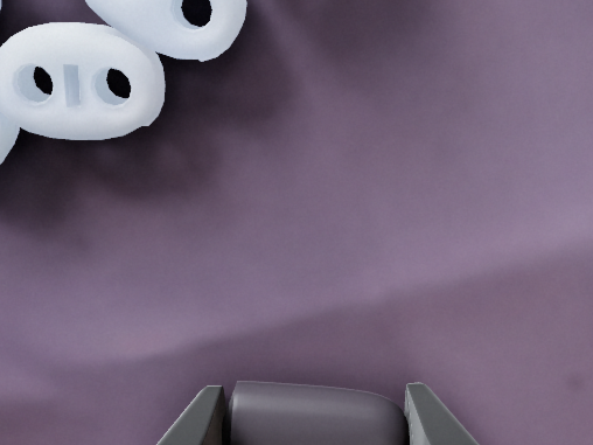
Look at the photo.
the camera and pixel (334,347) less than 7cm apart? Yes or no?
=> No
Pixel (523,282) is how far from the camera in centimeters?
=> 10.4cm
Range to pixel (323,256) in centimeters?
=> 10.2cm
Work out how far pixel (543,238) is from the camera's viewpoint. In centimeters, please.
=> 10.1cm
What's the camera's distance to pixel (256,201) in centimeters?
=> 9.9cm
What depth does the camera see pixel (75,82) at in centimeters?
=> 8.7cm
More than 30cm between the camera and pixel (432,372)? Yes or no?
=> No
